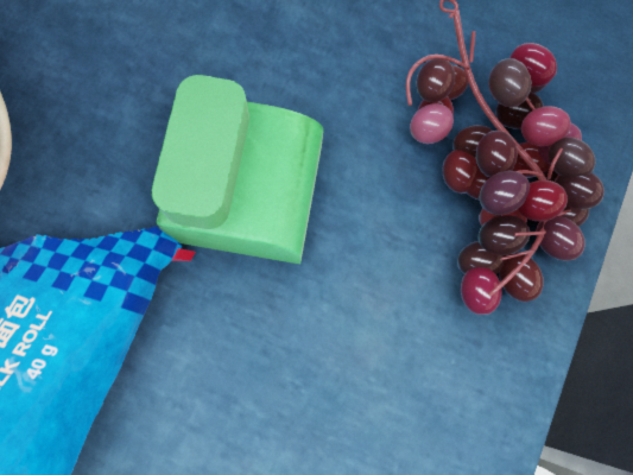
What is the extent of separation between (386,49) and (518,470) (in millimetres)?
219

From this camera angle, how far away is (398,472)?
0.242 m

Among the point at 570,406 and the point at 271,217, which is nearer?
the point at 271,217

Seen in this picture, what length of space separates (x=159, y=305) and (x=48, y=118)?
114mm

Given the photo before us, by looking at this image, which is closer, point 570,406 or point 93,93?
point 93,93

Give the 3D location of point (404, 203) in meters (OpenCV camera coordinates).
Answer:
(0.044, -0.017, 0.271)

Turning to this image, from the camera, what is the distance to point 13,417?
0.184 m

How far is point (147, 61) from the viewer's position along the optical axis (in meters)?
0.285

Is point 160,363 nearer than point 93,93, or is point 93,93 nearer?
point 160,363

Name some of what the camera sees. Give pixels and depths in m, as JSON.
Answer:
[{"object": "dark red grapes", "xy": [569, 190], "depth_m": 0.243}, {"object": "green block", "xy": [220, 145], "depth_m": 0.216}]

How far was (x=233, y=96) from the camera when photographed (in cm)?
22.2

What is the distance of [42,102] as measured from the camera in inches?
10.91

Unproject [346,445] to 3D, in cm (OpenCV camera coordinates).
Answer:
(1.3, 9.4, 24.3)

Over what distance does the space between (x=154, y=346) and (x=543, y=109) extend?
0.680ft

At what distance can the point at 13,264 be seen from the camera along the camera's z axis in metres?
0.227

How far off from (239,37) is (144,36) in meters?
0.051

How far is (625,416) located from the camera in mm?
419

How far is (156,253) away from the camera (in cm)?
23.8
